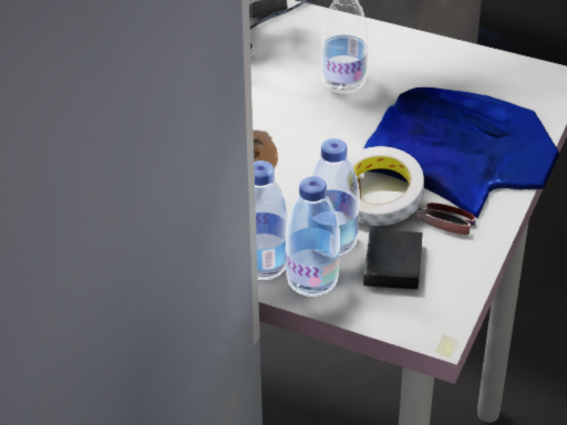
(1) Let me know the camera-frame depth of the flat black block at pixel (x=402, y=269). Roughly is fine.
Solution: 1.7 meters.
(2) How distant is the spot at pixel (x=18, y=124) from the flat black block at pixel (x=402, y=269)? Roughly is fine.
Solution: 0.8 meters.
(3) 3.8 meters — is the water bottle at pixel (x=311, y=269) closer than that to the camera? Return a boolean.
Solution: True
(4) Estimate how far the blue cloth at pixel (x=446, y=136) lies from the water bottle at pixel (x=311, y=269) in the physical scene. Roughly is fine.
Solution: 0.4 meters.
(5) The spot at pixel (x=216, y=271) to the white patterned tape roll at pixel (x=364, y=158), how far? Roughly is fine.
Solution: 0.4 meters.
